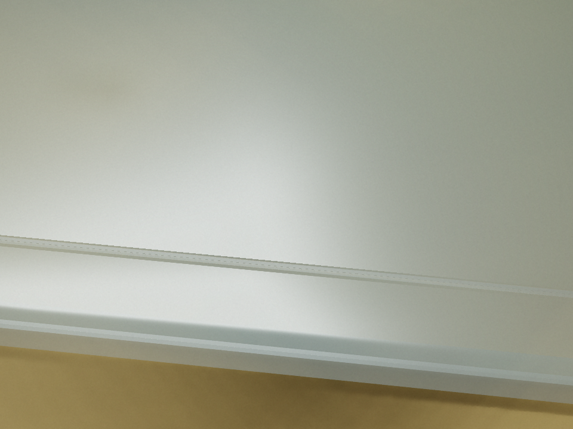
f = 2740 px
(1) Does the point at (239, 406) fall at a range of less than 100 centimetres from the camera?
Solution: Yes
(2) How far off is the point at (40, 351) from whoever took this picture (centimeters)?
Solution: 50.9 centimetres
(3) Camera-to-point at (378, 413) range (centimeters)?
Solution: 49.6 centimetres
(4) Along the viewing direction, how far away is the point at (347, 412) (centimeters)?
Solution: 49.7 centimetres
